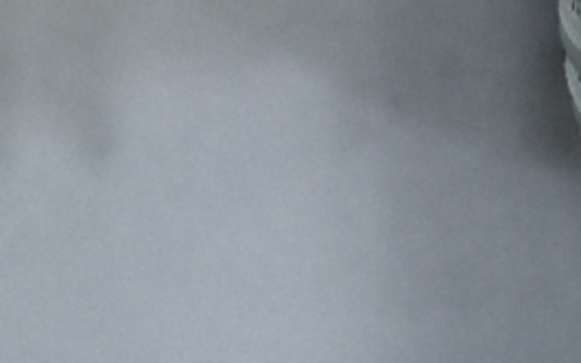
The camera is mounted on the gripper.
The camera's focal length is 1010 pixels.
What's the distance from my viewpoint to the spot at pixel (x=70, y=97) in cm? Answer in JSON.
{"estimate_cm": 19.3}
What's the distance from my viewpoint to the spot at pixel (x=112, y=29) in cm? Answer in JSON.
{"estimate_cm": 19.1}
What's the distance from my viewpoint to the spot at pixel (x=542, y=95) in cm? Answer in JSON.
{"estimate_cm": 19.8}
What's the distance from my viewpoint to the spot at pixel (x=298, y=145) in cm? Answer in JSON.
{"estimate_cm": 19.7}
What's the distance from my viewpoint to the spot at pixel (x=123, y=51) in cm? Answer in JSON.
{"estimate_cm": 19.2}
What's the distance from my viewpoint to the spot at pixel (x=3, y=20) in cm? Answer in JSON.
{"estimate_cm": 18.9}
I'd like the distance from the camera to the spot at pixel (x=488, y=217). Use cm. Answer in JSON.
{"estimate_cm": 20.2}
